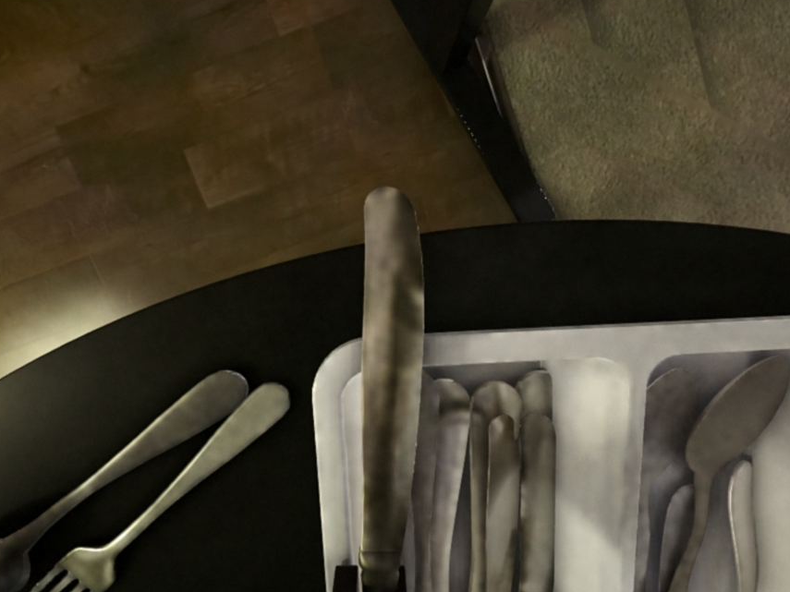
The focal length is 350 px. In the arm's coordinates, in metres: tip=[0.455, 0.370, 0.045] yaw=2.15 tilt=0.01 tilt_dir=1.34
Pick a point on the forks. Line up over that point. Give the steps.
Forks: at (99, 578)
Going straight down, the gripper lands at: (371, 501)
Error right in the image: about -0.126 m
Error up in the image: about -0.039 m
Image right, in the arm's axes = (cos(yaw), sin(yaw)) = (cos(2.15), sin(2.15)) = (-0.547, 0.837)
Image up, in the arm's axes = (-sin(yaw), cos(yaw)) = (-0.837, -0.547)
Move = error right * image right + error up * image up = -0.126 * (-0.547, 0.837) + (-0.039) * (-0.837, -0.547) = (0.102, -0.084) m
Goal = tip + move = (0.455, 0.370) + (0.102, -0.084) = (0.557, 0.286) m
Length of the move = sqrt(0.102^2 + (-0.084)^2) = 0.132 m
Already lined up (within 0.02 m)? 0.132 >= 0.02, so no
